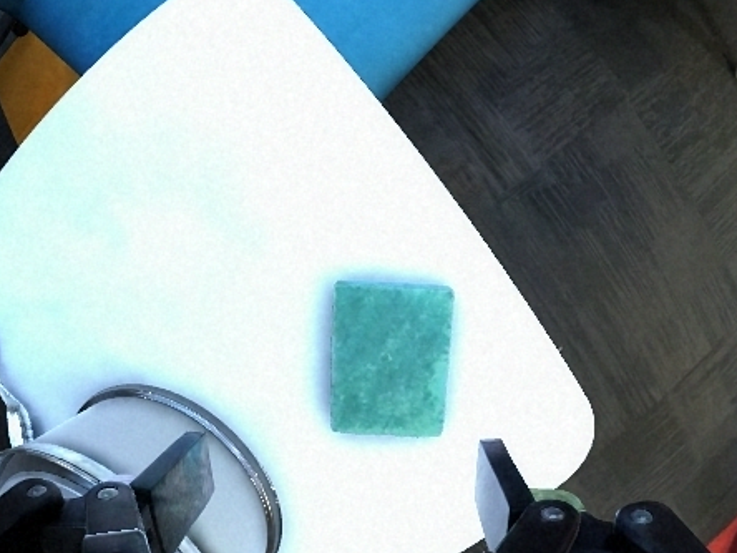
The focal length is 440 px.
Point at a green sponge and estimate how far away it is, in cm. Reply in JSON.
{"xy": [390, 359], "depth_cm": 22.2}
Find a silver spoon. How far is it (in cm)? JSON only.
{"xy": [22, 424], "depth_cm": 24.9}
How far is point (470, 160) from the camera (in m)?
0.834
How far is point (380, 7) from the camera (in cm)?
39.0
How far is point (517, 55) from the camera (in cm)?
81.0
